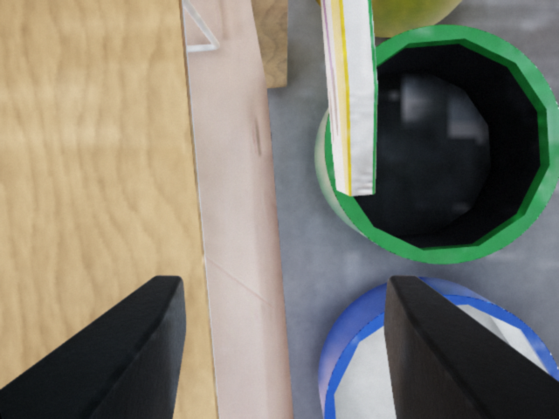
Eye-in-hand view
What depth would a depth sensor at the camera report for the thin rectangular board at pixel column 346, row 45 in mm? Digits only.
89
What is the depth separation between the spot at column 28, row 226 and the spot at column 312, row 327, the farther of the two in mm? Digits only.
147
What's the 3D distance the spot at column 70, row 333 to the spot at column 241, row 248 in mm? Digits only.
163
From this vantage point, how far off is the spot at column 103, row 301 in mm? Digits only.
149
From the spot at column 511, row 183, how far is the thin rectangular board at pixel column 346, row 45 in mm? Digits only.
180
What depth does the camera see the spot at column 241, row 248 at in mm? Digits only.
309
